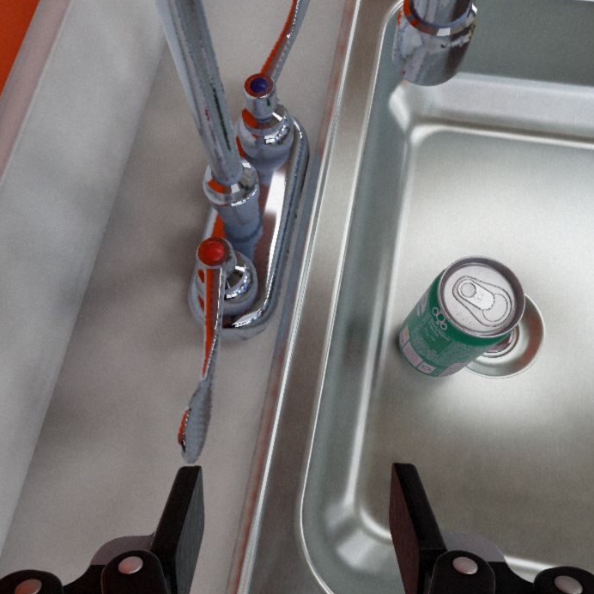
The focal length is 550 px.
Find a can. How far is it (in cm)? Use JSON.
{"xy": [477, 315], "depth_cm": 33.3}
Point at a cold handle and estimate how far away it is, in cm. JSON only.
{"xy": [258, 116], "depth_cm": 31.5}
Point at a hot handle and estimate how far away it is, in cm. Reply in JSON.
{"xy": [221, 276], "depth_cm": 27.0}
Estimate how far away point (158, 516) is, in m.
0.30
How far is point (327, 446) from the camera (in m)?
0.38
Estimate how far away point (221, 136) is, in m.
0.25
